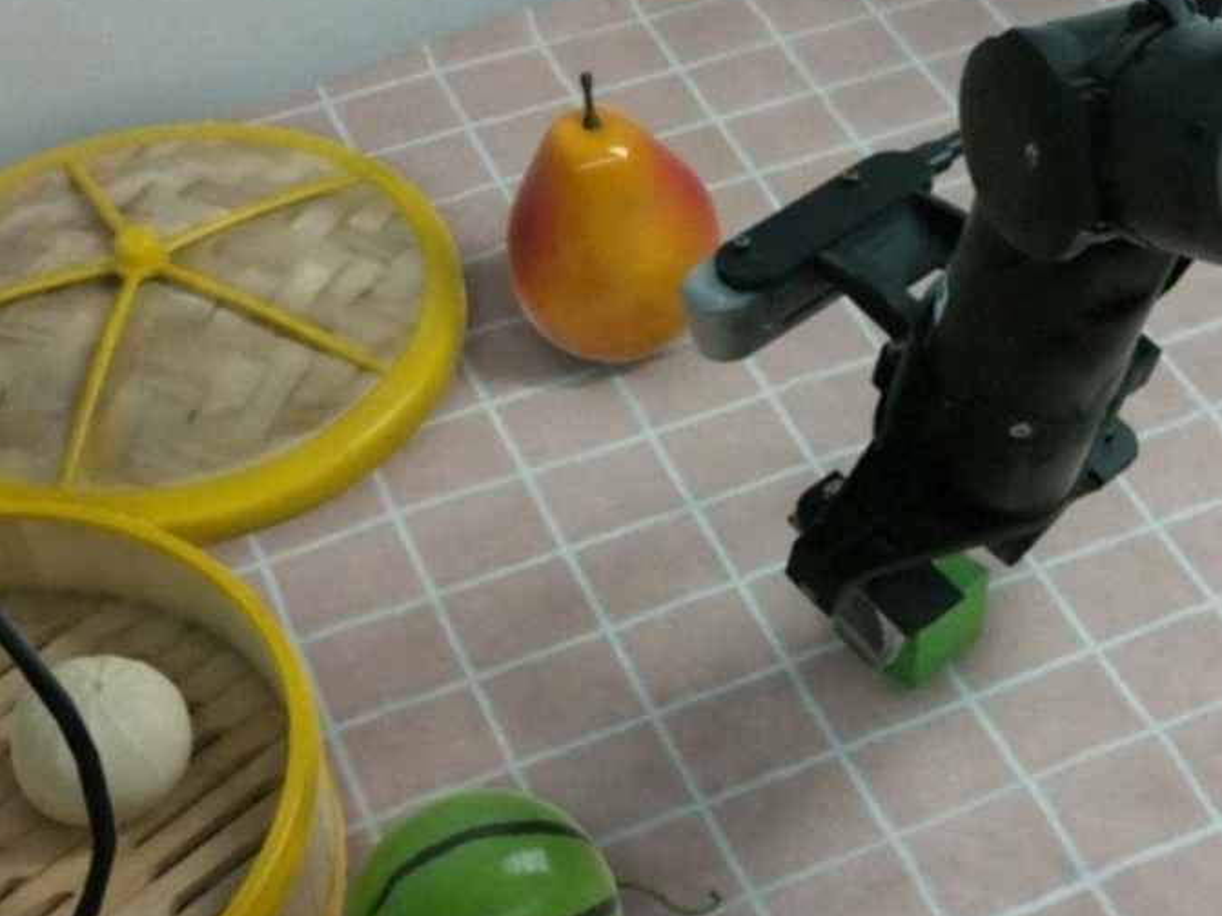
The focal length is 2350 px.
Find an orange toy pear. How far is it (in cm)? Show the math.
Pixel: (609, 197)
Opposite edges: (559, 346), (661, 142)
Apparent size = sqrt((661 - 559)^2 + (346 - 142)^2) = 228 px
Physical size: about 8.4 cm
Distance = focal length * physical size / apparent size = 2350 * 8.4 / 228 = 86.6 cm
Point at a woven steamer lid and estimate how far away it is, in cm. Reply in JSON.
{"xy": [283, 263], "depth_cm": 87.1}
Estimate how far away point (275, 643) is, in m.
0.695
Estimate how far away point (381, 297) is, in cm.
86.8
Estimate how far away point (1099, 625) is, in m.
0.792
